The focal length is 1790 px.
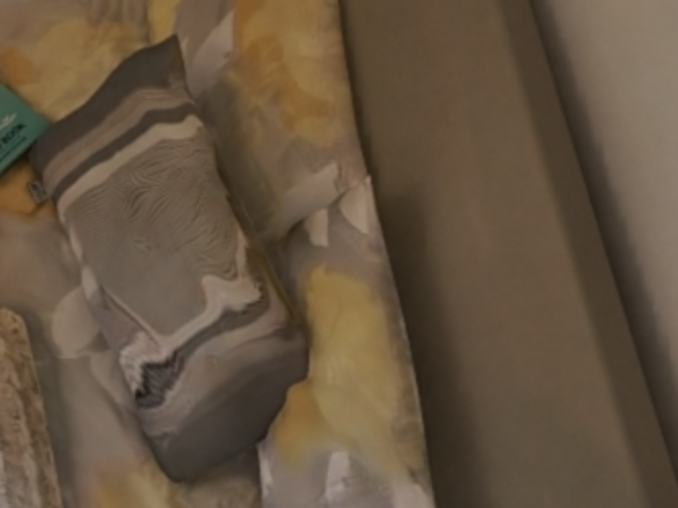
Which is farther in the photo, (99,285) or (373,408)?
(99,285)

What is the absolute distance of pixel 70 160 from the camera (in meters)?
2.948

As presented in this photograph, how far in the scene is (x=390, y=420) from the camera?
8.495 feet

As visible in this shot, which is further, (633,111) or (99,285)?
(99,285)

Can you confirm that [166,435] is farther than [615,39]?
Yes

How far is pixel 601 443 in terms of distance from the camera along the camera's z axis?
7.740 ft

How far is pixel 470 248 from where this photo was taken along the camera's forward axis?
264.8 centimetres

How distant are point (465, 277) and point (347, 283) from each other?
0.590 ft

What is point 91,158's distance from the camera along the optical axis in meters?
2.921

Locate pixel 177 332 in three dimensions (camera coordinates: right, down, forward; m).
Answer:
(-0.250, 0.122, 2.758)

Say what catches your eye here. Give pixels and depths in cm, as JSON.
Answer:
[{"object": "grey striped pillow", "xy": [175, 255], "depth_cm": 278.1}]

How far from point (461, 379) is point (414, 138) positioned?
1.299 ft

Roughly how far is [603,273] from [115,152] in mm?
879

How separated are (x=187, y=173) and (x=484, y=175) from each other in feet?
1.649

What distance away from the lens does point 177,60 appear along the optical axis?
291.6 centimetres

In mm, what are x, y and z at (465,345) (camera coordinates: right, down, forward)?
(187, 134, 2654)

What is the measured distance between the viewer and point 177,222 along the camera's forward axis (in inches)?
110.57

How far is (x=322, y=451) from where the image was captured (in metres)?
2.633
